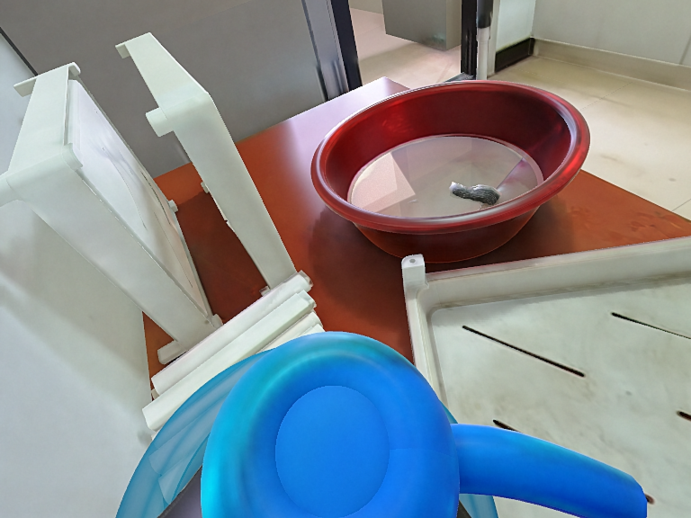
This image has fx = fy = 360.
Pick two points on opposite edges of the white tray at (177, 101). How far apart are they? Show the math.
True size ≈ 42.5 cm
Opposite edges: (133, 38), (288, 276)
Size in pixels = √((288 - 133)² + (276 - 38)²) = 284 px
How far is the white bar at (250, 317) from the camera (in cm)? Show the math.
True size ≈ 23.0 cm
Opposite edges: (153, 386), (308, 277)
Size in pixels = √((308 - 153)² + (386 - 277)²) = 189 px
Depth = focal length × true size / size in pixels = 360 × 23.0 / 189 = 43.8 cm
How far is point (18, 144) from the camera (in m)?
0.350
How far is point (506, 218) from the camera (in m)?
0.392
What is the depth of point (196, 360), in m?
0.448
